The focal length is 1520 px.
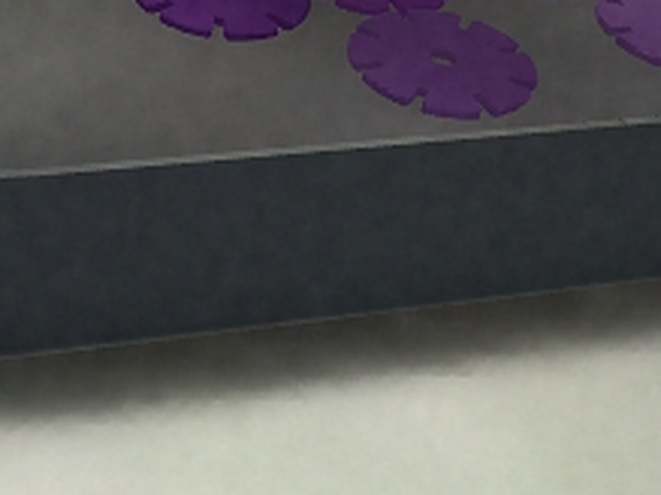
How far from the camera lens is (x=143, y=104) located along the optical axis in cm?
23.9

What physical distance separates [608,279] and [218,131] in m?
0.063

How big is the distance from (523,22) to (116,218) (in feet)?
0.413

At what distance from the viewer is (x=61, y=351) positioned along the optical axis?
7.65 inches

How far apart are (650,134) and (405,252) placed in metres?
0.035

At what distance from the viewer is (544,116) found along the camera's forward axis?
256 mm

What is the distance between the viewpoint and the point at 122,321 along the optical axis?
0.193 m

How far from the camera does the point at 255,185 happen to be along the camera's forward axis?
180 mm

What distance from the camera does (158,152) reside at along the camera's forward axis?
0.230m

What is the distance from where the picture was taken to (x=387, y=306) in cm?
21.0

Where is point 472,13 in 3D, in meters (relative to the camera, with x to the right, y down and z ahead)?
(0.026, -0.043, 0.280)

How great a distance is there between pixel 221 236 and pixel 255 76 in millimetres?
71

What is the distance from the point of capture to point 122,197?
0.569 feet

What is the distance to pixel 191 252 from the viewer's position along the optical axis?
0.610 feet

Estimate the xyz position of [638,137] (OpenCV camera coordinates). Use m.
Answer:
(0.039, -0.014, 0.197)

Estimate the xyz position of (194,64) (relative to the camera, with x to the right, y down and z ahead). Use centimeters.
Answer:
(-2.3, -3.0, 25.1)
